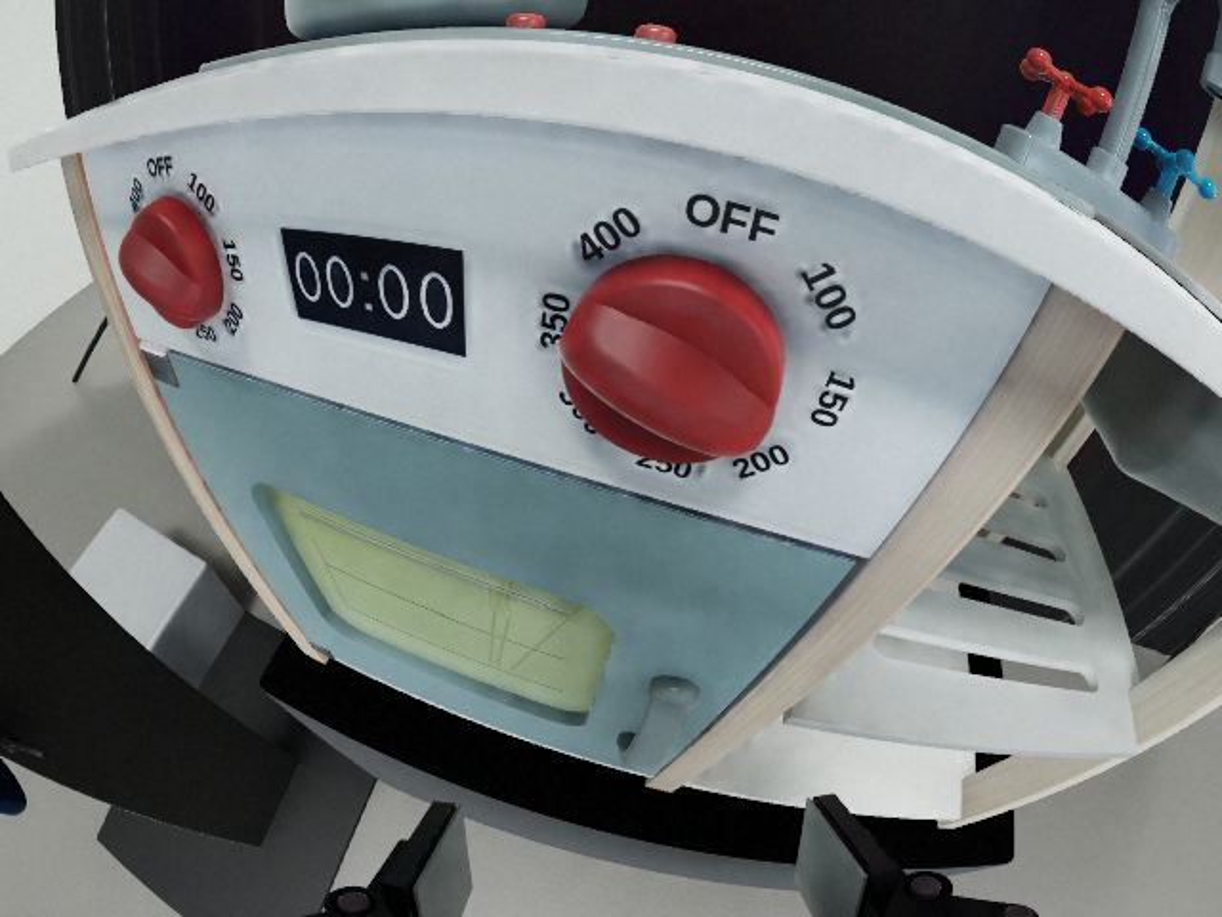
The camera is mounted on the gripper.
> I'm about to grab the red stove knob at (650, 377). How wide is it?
Roughly 1.5 inches.
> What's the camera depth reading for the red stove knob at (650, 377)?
Roughly 3.1 inches.
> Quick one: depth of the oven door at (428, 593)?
Roughly 8.2 inches.
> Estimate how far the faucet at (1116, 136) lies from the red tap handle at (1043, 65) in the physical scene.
Roughly 2.4 inches.
